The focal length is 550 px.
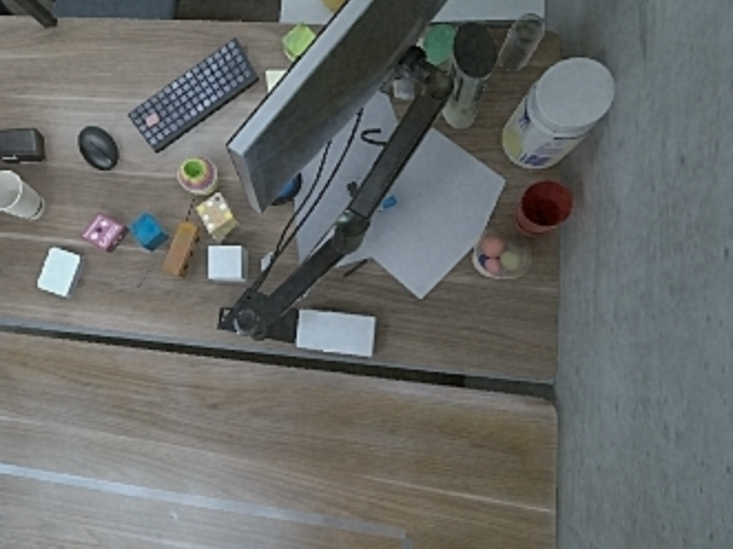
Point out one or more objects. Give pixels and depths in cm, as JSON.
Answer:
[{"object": "white paper cup", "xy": [12, 191], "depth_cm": 104.9}, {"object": "keyboard", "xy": [191, 89], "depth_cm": 111.6}, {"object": "white tub", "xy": [539, 142], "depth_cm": 100.7}, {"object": "jar", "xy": [470, 87], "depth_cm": 96.7}]

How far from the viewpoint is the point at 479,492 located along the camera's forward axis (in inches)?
39.99

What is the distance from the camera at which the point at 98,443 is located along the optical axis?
0.997 m

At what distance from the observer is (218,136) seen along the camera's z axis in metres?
1.122

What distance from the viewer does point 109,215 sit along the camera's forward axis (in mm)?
1093

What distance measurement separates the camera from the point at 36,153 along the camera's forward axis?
3.512 feet

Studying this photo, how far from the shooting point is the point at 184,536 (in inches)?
38.74

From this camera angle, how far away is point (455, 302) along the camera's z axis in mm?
1094

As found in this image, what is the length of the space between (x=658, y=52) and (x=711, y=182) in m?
0.234

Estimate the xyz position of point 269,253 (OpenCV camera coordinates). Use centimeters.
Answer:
(-21.0, -4.4, 109.4)

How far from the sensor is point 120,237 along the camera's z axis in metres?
1.073

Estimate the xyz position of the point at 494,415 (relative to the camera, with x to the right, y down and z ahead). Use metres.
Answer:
(0.197, 0.238, 1.033)

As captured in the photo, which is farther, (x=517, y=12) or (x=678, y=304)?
(x=517, y=12)

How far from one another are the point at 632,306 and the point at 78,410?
0.952m

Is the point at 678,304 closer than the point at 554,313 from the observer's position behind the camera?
Yes

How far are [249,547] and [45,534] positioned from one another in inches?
15.94

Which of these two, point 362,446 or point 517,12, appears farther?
point 517,12

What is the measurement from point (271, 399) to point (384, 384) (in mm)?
208
